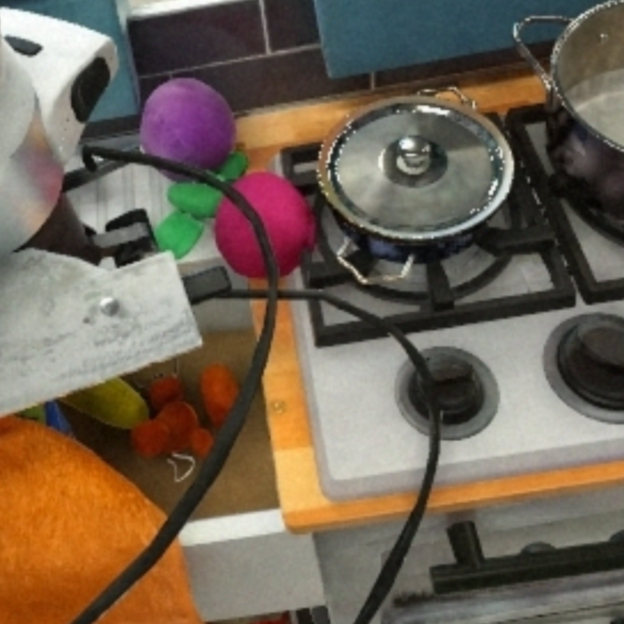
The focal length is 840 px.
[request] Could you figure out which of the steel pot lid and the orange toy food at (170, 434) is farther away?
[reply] the orange toy food
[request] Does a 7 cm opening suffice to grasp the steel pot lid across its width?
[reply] no
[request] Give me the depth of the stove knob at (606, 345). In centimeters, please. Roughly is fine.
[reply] ~40 cm
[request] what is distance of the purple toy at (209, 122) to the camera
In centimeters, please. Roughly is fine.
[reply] ~51 cm
